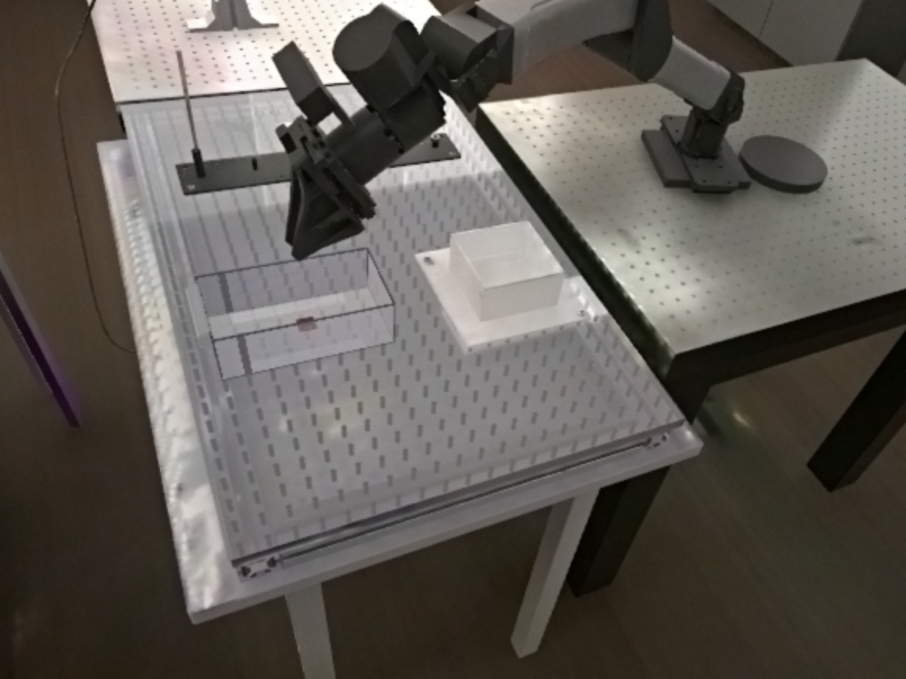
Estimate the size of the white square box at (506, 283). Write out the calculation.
Physical size ~ 15.1 cm
Edge pixels: (448, 316), (554, 258)
Apparent size = sqrt((554 - 448)**2 + (316 - 258)**2) = 121 px
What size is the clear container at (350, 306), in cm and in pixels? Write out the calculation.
Physical size ~ 21.0 cm
Edge pixels: (196, 331), (388, 288)
Apparent size = sqrt((388 - 196)**2 + (331 - 288)**2) = 197 px
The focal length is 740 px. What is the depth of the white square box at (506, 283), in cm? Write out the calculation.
Depth = focal length * physical size / apparent size = 740 * 15.1 / 121 = 92.3 cm
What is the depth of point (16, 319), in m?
1.367
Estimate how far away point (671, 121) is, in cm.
120.6
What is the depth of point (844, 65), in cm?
151.6
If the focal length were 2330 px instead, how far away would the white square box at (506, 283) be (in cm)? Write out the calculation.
Depth = focal length * physical size / apparent size = 2330 * 15.1 / 121 = 290.8 cm
